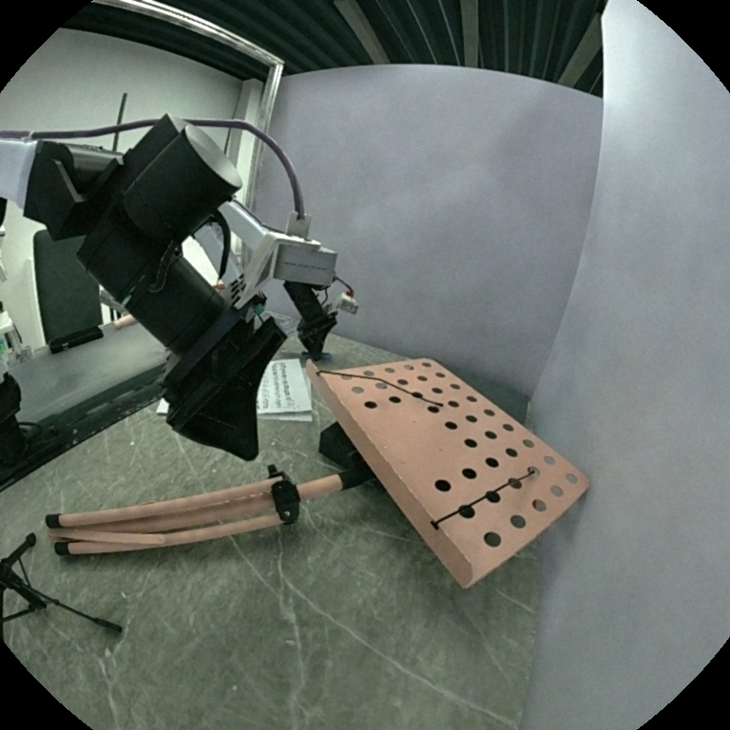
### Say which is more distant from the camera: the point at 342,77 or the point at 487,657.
the point at 342,77

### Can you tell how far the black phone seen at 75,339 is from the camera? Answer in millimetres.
619 mm

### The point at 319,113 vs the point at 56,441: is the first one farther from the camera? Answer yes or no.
yes

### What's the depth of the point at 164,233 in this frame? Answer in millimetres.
146 mm

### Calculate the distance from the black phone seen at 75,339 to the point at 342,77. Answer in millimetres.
1116 mm

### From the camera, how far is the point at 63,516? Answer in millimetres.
206 mm

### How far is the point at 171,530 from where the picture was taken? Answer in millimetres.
296 mm

